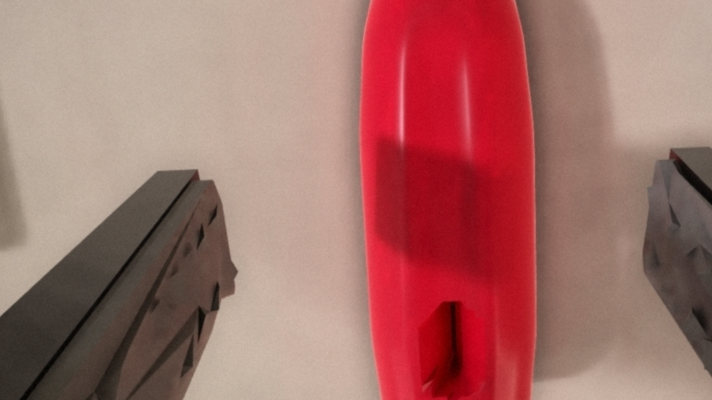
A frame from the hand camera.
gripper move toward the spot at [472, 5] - Right by 0.6 cm, up by 2.0 cm, forward by 2.8 cm.
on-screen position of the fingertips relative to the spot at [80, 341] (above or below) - Above.
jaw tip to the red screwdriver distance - 2.3 cm.
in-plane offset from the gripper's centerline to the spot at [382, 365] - Left by 0.9 cm, down by 3.8 cm.
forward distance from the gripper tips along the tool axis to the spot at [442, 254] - 1.9 cm.
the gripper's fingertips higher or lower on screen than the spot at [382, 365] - Higher.
